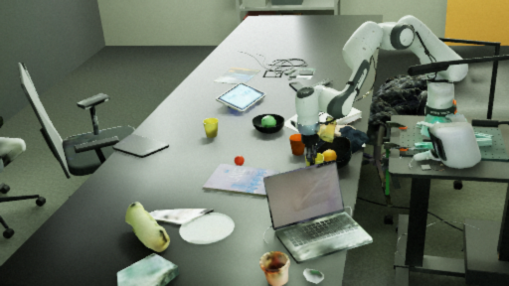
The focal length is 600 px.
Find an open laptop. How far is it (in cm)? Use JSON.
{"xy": [306, 196], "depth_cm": 232.6}
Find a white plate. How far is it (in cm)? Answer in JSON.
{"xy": [219, 223], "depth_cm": 236.9}
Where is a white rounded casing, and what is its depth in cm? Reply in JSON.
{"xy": [461, 151], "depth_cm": 248.3}
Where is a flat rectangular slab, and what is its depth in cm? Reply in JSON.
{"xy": [131, 148], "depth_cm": 299.7}
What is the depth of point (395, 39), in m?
2.346
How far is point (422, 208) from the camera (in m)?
2.881
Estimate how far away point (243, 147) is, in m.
2.954
